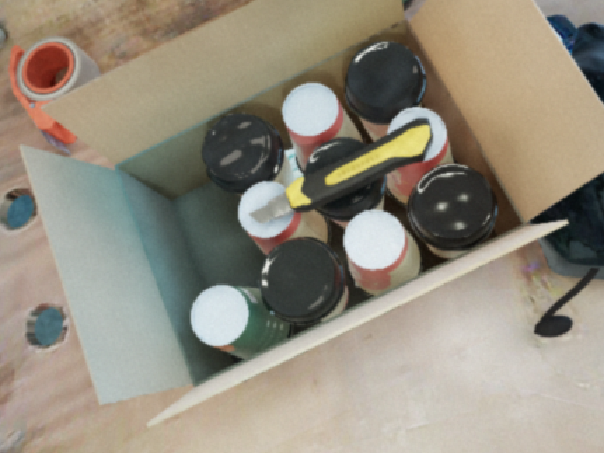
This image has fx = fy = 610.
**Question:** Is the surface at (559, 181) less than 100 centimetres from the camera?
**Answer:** yes

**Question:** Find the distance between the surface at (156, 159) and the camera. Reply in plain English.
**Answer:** The surface at (156, 159) sits about 66.2 centimetres away.

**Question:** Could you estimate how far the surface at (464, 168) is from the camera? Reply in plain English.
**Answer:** Around 55.6 centimetres.

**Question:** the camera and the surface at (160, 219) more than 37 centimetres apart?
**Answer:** yes

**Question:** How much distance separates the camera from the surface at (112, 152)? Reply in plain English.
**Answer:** Around 62.4 centimetres.

